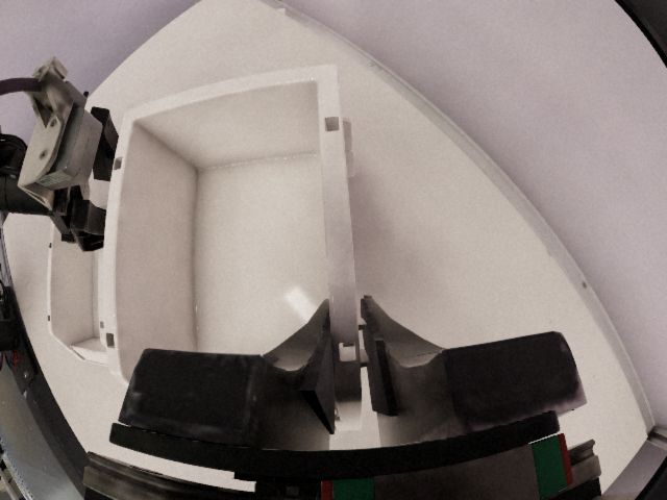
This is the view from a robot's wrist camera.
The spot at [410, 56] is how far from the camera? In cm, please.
The spot at [410, 56] sits about 31.2 centimeters away.
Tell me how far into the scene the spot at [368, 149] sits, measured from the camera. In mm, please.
Depth: 313 millimeters.
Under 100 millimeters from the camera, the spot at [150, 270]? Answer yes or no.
No
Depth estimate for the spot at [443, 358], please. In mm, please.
Close to 35 millimeters.
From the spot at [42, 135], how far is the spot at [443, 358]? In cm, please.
Around 20.4 centimeters.
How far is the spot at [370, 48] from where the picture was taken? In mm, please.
Maybe 359 millimeters.
